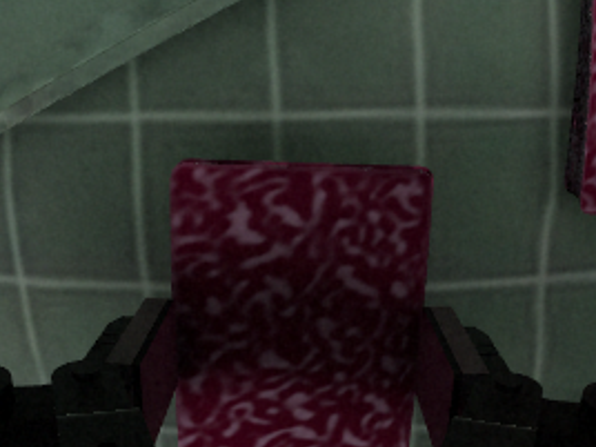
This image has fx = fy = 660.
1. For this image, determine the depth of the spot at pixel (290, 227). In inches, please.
Close to 5.7 inches.
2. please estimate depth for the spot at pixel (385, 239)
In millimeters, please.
About 145 millimeters from the camera.
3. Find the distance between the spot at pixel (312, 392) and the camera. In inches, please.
That's 6.1 inches.
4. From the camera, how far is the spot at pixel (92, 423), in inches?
Estimated at 3.4 inches.
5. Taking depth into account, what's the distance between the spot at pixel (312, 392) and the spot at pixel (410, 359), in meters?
That's roughly 0.024 meters.
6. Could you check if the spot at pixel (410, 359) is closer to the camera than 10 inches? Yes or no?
yes
